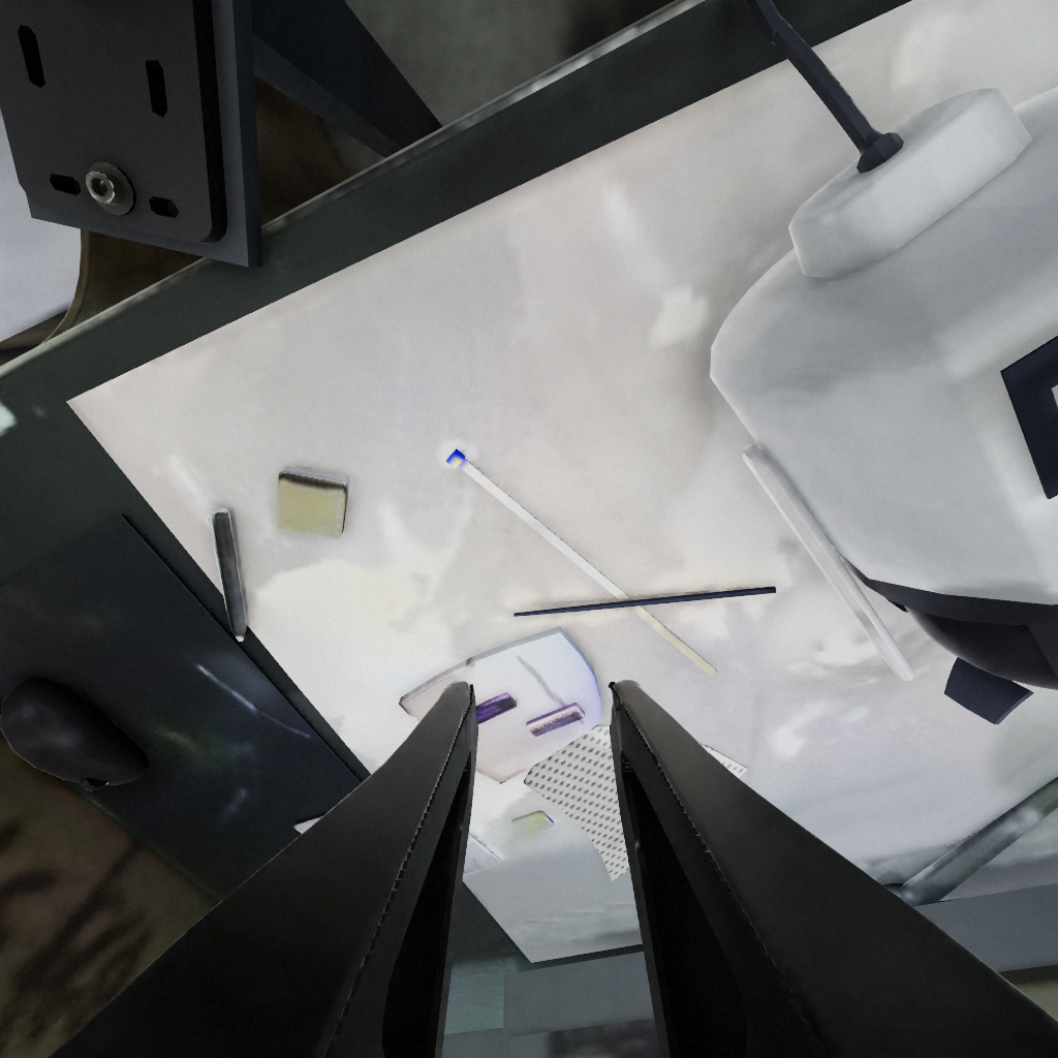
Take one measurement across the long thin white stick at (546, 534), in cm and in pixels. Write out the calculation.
Real span ≈ 12.8 cm
Endpoints: (450, 454), (626, 600)
Span in the image = sqrt((626 - 450)^2 + (600 - 454)^2) = 229 px
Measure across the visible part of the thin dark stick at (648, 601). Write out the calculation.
Real span ≈ 14.8 cm
Endpoints: (513, 615), (775, 589)
Span in the image = sqrt((775 - 513)^2 + (615 - 589)^2) = 263 px
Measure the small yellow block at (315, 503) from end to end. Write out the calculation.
Real span ≈ 3.4 cm
Endpoints: (278, 497), (345, 508)
Span in the image = sqrt((345 - 278)^2 + (508 - 497)^2) = 68 px
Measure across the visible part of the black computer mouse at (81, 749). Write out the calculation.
Real span ≈ 9.6 cm
Endpoints: (8, 693), (125, 783)
Span in the image = sqrt((125 - 8)^2 + (783 - 693)^2) = 148 px
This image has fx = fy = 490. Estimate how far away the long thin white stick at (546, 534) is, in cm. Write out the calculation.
Depth = focal length * real span / span in the image = 490 * 12.8 / 229 = 27.4 cm
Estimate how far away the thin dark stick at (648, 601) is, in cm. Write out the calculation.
Depth = focal length * real span / span in the image = 490 * 14.8 / 263 = 27.6 cm
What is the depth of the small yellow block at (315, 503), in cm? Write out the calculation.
Depth = focal length * real span / span in the image = 490 * 3.4 / 68 = 24.5 cm
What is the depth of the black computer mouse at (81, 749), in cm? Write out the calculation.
Depth = focal length * real span / span in the image = 490 * 9.6 / 148 = 31.8 cm
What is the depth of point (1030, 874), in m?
0.405
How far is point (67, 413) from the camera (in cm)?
24.4
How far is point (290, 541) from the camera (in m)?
0.274
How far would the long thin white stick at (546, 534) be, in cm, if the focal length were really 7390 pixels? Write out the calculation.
Depth = focal length * real span / span in the image = 7390 * 12.8 / 229 = 413.1 cm
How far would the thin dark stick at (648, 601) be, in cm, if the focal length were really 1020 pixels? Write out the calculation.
Depth = focal length * real span / span in the image = 1020 * 14.8 / 263 = 57.4 cm
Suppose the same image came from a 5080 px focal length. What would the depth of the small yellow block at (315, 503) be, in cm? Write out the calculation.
Depth = focal length * real span / span in the image = 5080 * 3.4 / 68 = 254.0 cm
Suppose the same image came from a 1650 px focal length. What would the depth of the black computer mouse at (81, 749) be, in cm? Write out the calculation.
Depth = focal length * real span / span in the image = 1650 * 9.6 / 148 = 107.0 cm
